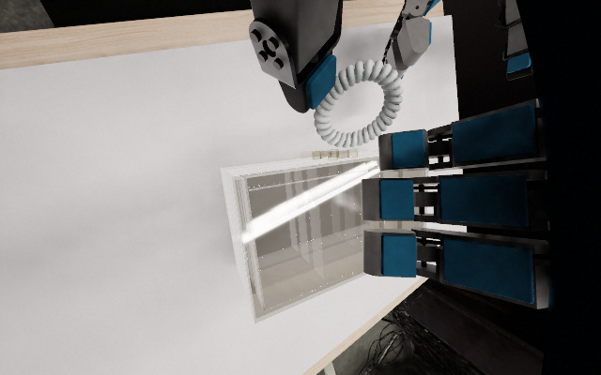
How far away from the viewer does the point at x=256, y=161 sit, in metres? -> About 0.266 metres from the camera.
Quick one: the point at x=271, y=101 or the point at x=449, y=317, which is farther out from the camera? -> The point at x=449, y=317 sits farther back.
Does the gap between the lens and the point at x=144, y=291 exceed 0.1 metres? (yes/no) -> yes
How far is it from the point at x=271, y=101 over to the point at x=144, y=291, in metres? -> Around 0.269 metres.
